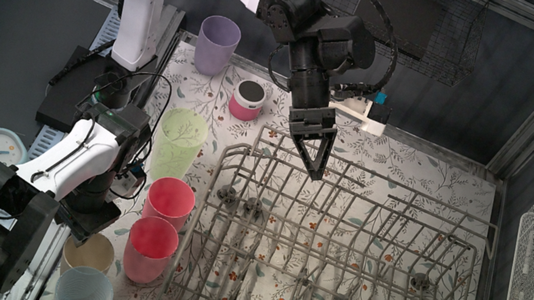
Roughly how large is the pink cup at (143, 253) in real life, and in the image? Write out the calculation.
True size ≈ 11.5 cm
Edges: (129, 278), (164, 219)
Size in the image = √((164 - 129)² + (278 - 219)²) = 69 px
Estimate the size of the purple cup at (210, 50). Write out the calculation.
True size ≈ 11.9 cm
Edges: (200, 72), (227, 18)
Size in the image = √((227 - 200)² + (72 - 18)²) = 60 px
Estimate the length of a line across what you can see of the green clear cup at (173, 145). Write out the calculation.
True size ≈ 7.8 cm
Edges: (154, 140), (199, 152)
Size in the image = √((199 - 154)² + (152 - 140)²) = 47 px
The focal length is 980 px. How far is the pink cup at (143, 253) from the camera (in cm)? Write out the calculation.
Distance = focal length × true size / size in the image = 980 × 11.5 / 69 = 163.3 cm
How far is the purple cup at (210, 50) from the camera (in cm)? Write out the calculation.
Distance = focal length × true size / size in the image = 980 × 11.9 / 60 = 194.4 cm
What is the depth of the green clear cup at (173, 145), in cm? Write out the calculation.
Distance = focal length × true size / size in the image = 980 × 7.8 / 47 = 162.6 cm
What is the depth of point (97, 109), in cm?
128.3
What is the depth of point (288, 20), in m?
1.355
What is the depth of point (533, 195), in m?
1.864
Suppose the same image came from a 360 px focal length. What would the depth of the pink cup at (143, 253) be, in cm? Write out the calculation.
Distance = focal length × true size / size in the image = 360 × 11.5 / 69 = 60.0 cm
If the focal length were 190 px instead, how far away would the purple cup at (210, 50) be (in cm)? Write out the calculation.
Distance = focal length × true size / size in the image = 190 × 11.9 / 60 = 37.7 cm
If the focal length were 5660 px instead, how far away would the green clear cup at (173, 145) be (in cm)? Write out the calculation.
Distance = focal length × true size / size in the image = 5660 × 7.8 / 47 = 939.3 cm
